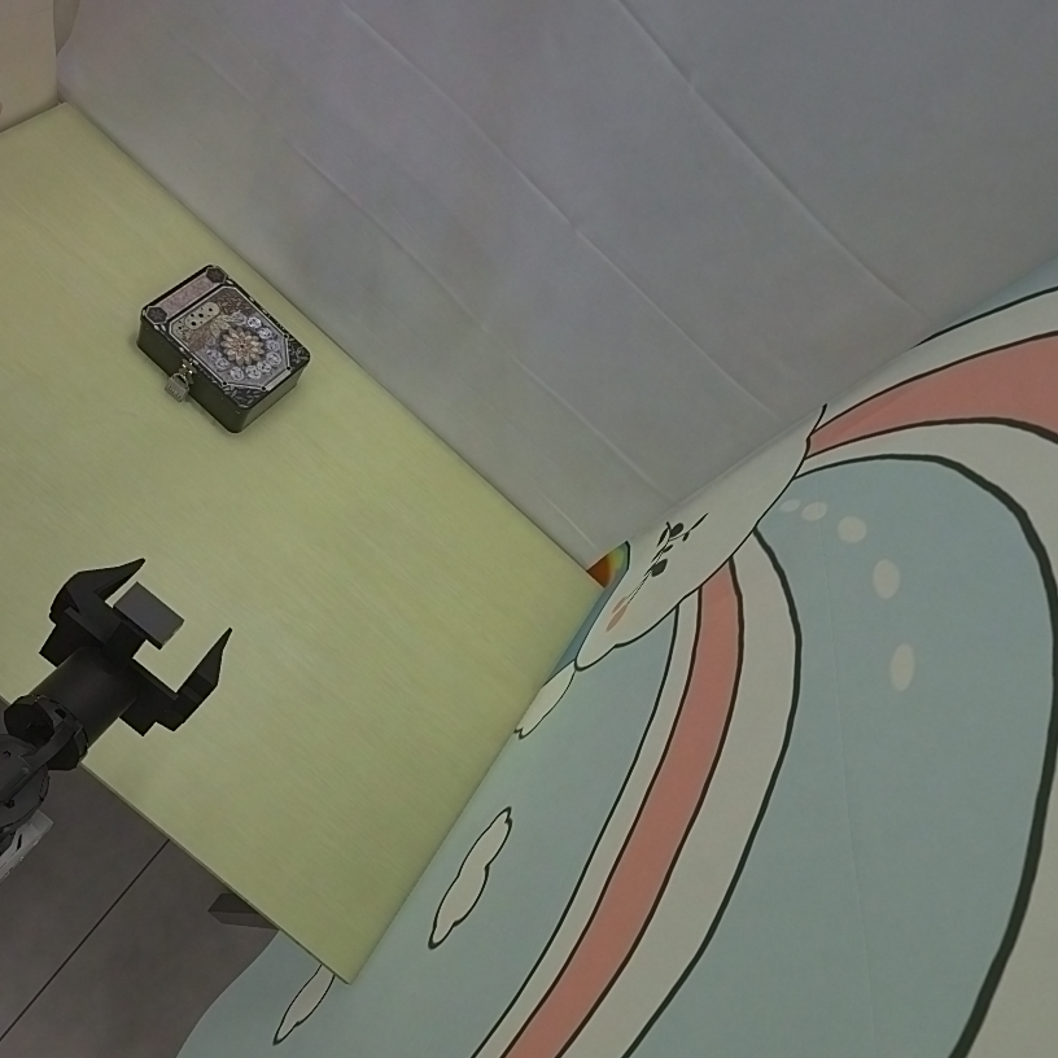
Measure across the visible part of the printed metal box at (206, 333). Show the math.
Actual span ≈ 18.2 cm
Edges: (163, 293), (277, 400)
Apparent span = √((277 - 163)² + (400 - 293)²) = 156 px
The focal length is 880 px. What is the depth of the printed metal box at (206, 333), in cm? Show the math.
Depth = focal length × actual span / apparent span = 880 × 18.2 / 156 = 102.7 cm
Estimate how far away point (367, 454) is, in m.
1.172
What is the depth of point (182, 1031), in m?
1.465
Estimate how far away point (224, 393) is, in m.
1.040
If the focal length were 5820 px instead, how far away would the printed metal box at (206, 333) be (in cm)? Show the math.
Depth = focal length × actual span / apparent span = 5820 × 18.2 / 156 = 679.0 cm
